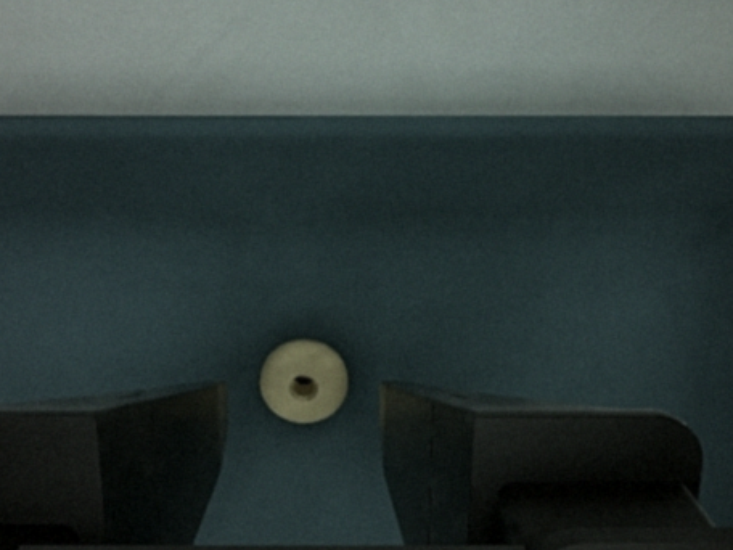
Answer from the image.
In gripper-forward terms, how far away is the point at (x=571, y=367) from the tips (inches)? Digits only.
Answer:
0.3
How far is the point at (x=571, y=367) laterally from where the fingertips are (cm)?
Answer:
right 5.8
